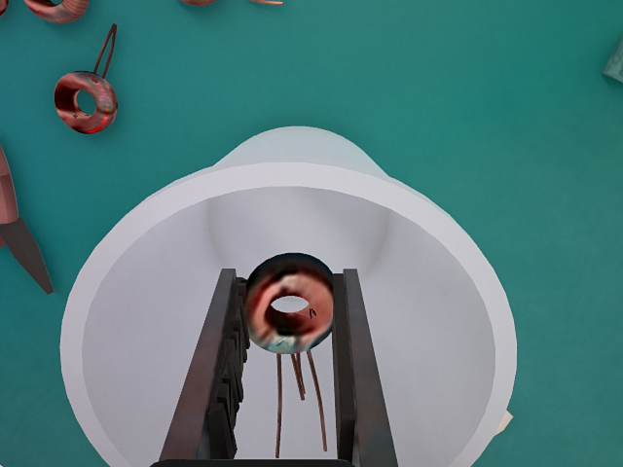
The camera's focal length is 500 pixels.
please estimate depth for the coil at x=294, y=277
0.130 m
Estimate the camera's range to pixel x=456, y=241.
0.128 m
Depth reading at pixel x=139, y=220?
0.126 m
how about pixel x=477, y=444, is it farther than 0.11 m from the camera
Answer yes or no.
yes
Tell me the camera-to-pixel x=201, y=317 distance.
0.231 m
